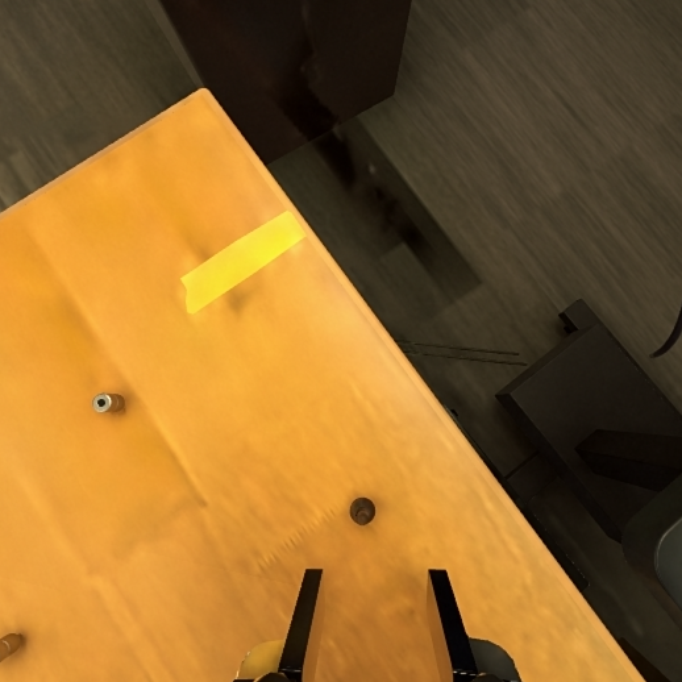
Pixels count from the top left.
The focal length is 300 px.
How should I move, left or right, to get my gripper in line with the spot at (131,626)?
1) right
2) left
2)
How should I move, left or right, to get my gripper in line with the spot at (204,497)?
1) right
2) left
2)
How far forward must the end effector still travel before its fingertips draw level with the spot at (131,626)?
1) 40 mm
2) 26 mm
1)
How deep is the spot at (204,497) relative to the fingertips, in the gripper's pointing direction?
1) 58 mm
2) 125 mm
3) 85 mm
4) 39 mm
1)
